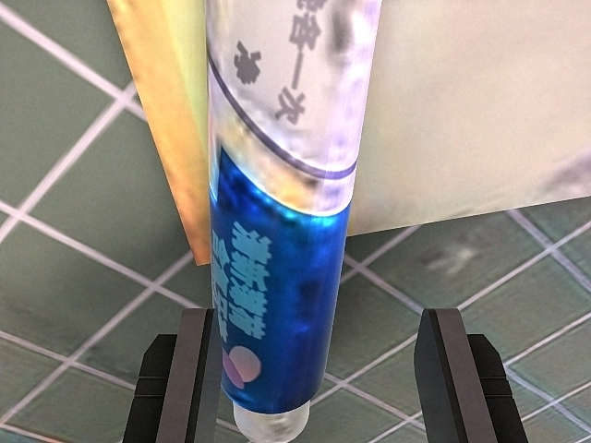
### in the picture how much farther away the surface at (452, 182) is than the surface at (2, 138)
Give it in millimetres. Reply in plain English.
24 millimeters more distance.

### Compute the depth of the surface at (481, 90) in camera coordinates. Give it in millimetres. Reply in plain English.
The surface at (481, 90) sits about 157 millimeters away.

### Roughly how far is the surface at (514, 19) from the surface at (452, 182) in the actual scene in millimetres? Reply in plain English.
That's roughly 49 millimeters.

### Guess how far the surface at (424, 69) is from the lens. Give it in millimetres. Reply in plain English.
The depth is 151 millimeters.

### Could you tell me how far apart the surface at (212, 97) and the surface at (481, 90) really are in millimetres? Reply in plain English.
Approximately 72 millimeters.

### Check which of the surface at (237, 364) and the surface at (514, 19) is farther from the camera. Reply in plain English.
The surface at (237, 364) is the more distant one.

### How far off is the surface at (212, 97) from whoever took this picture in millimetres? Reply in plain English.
It's 132 millimeters away.

